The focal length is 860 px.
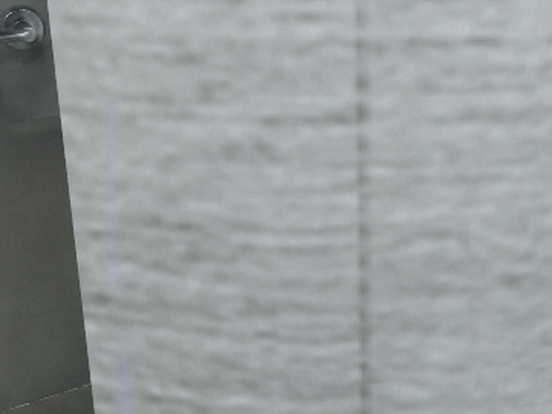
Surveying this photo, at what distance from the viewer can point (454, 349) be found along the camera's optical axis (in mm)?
102

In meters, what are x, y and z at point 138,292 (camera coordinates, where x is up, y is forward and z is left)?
(-0.010, 0.107, 0.016)

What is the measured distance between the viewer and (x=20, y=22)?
1519 millimetres

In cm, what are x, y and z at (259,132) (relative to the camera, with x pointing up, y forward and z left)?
(0.8, 9.6, 0.2)

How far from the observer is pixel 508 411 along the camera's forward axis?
106 mm

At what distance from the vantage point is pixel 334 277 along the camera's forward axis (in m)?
0.099

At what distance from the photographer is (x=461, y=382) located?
0.339 feet

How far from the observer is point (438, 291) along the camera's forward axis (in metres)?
0.099

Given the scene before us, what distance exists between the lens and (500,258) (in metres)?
0.098

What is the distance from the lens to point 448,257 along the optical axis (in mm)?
98

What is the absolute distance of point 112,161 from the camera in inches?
4.04
